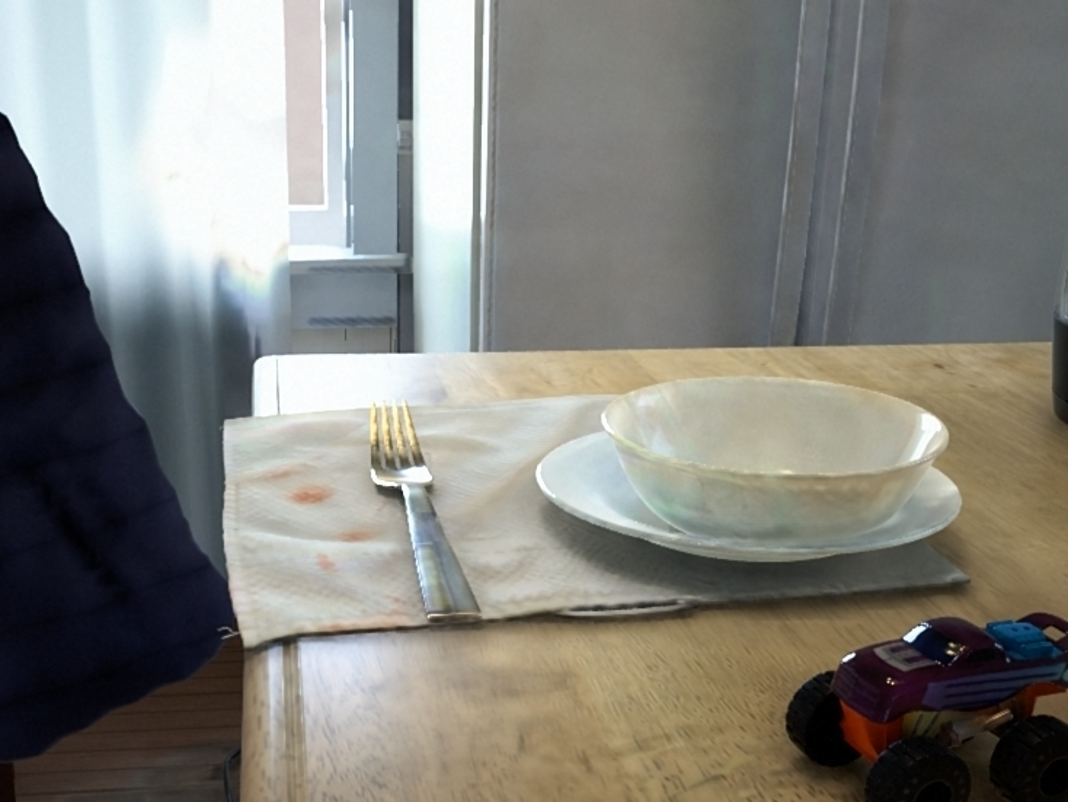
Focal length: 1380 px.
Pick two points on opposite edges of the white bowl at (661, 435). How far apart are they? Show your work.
Actual size ~ 11.7 cm
Edges: (618, 459), (933, 459)
Size in pixels = 933 - 618 = 315 px
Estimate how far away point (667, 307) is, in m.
1.75
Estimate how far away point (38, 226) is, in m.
1.19
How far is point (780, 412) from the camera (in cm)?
61.9
